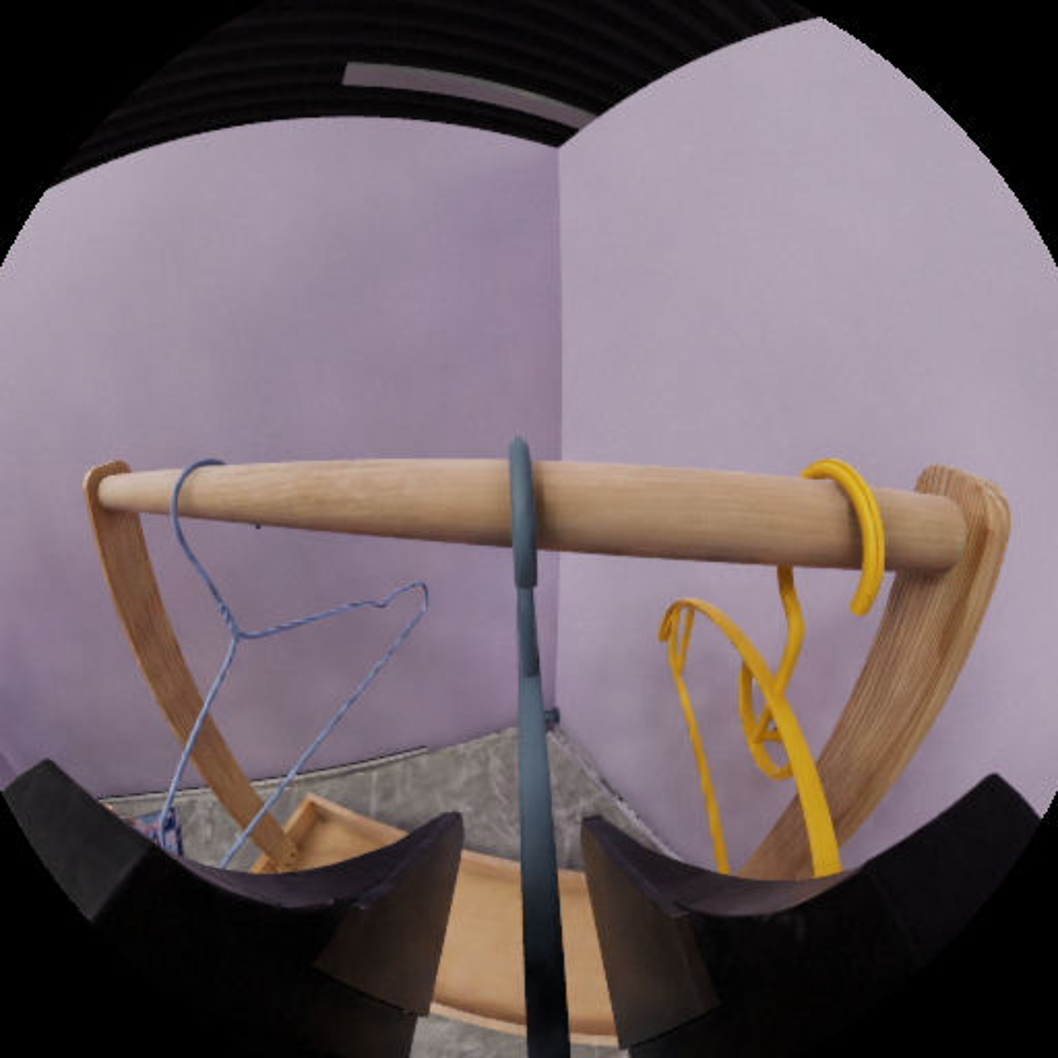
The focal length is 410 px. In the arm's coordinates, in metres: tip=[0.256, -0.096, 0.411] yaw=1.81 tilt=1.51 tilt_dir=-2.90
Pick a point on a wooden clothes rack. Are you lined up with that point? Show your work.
Wooden clothes rack: pixel (926, 525)
Going straight down, the gripper lands at: (533, 981)
Offset right in the image ≈ 0.128 m
Offset up in the image ≈ 0.014 m
Image right, in the arm's axes = (cos(yaw), sin(yaw)) = (cos(1.81), sin(1.81)) = (-0.237, 0.972)
Image up, in the arm's axes = (-sin(yaw), cos(yaw)) = (-0.972, -0.237)
Move = offset right × image right + offset up × image up = 0.128 × (-0.237, 0.972) + 0.014 × (-0.972, -0.237) = (-0.044, 0.121) m
New position = tip + move = (0.256, -0.096) + (-0.044, 0.121) = (0.212, 0.025) m
Distance to move = √((-0.044)² + 0.121²) = 0.129 m
Lined up (within 0.02 m)? 0.129 ≥ 0.02, so no
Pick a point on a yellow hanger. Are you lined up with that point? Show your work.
Yellow hanger: pixel (786, 730)
Going straight down, the gripper lands at: (533, 981)
Offset right in the image ≈ 0.093 m
Offset up in the image ≈ 0.015 m
Image right, in the arm's axes = (cos(yaw), sin(yaw)) = (cos(1.81), sin(1.81)) = (-0.237, 0.972)
Image up, in the arm's axes = (-sin(yaw), cos(yaw)) = (-0.972, -0.237)
Move = offset right × image right + offset up × image up = 0.093 × (-0.237, 0.972) + 0.015 × (-0.972, -0.237) = (-0.037, 0.087) m
New position = tip + move = (0.256, -0.096) + (-0.037, 0.087) = (0.219, -0.009) m
Distance to move = √((-0.037)² + 0.087²) = 0.095 m
Lined up (within 0.02 m)? 0.095 ≥ 0.02, so no
